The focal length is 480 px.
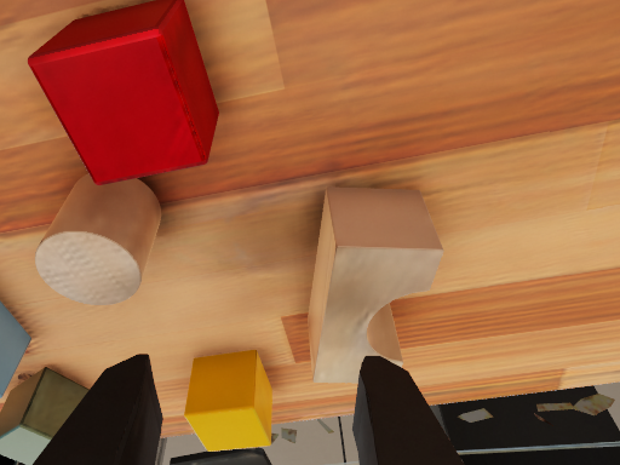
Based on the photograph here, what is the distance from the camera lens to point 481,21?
0.403ft

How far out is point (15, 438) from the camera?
18.3cm

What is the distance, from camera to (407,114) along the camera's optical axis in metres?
0.137

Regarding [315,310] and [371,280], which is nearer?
[371,280]

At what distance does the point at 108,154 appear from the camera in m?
0.107

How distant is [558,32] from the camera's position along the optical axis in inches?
4.95

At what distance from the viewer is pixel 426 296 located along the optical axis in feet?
0.603

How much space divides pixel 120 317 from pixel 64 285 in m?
0.057

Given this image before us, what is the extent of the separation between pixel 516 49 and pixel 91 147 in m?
0.108

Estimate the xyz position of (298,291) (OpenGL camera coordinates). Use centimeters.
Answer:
(-0.4, -2.2, -17.9)

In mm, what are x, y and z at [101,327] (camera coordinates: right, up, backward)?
(-84, -38, -187)

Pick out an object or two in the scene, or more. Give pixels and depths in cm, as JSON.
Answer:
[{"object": "yellow block", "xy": [223, 389], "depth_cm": 18.5}, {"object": "wooden arch block", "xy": [373, 242], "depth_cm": 13.0}, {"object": "cylinder", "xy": [98, 224], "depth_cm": 12.2}, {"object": "red block", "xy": [136, 72], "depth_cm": 9.6}]

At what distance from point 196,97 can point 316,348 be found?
0.089 meters

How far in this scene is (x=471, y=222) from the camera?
0.162m

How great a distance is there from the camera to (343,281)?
0.135 meters

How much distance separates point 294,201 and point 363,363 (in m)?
0.058

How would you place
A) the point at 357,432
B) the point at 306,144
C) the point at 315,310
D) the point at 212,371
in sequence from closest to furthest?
the point at 357,432, the point at 306,144, the point at 315,310, the point at 212,371

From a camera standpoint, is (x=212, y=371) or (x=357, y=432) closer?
(x=357, y=432)
